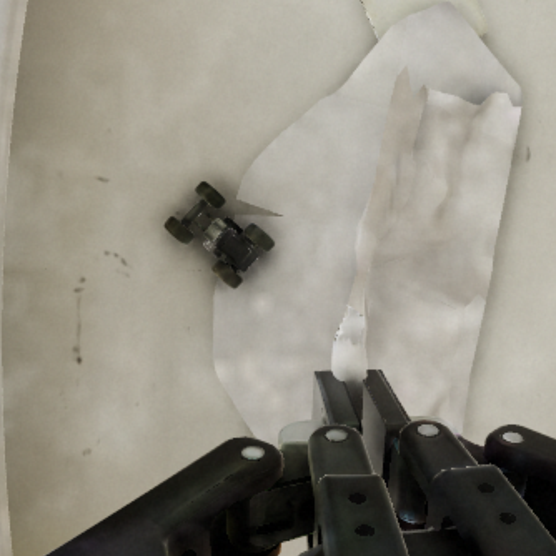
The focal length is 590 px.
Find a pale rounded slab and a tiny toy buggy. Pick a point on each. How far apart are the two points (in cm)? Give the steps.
Pale rounded slab: pixel (398, 4), depth ≈ 21.7 cm
Tiny toy buggy: pixel (235, 247), depth ≈ 22.4 cm
Difference in the image plane ≈ 12.5 cm
Depth difference = 22.4 − 21.7 = 0.7 cm
Straight-line distance = √(difference in the image plane² + depth difference²) = √(12.5² + 0.7²) = 12.5 cm
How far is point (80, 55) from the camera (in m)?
0.22
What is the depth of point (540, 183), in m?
0.23
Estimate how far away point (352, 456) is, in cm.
11.4
